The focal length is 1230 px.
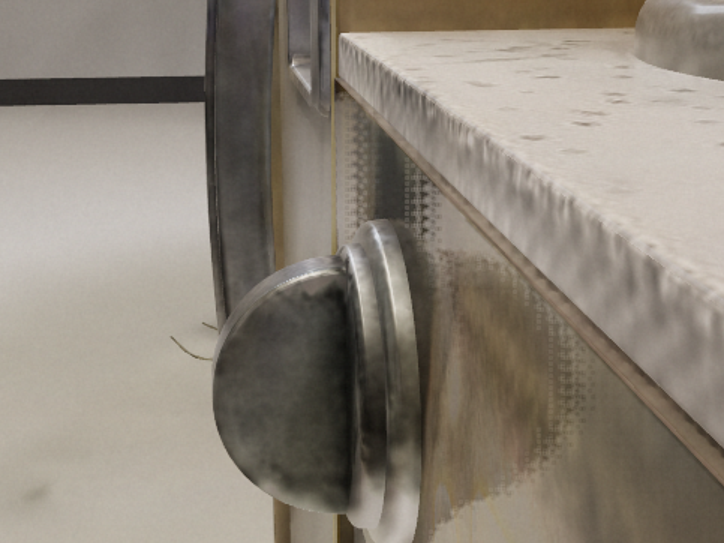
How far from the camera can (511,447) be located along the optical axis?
0.129m

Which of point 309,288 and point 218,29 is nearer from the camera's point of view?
point 309,288

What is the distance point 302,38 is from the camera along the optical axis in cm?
45.2

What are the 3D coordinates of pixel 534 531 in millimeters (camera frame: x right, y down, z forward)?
(17, 25, 121)

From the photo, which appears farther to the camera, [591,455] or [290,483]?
[290,483]

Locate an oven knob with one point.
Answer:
[282,383]

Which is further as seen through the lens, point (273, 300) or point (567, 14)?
point (567, 14)

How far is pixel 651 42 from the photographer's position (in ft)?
0.682

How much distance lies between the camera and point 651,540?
0.292ft

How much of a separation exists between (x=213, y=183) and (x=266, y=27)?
0.143ft

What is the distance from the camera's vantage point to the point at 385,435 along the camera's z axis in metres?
0.187

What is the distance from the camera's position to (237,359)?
0.659ft

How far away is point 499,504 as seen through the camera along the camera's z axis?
0.444ft

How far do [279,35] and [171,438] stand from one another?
38.69 inches

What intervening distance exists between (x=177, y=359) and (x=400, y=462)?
5.093ft

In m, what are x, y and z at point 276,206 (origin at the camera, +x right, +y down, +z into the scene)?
(-0.039, -0.029, 0.554)

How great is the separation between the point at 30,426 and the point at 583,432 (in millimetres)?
1448

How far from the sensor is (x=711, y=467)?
0.258 ft
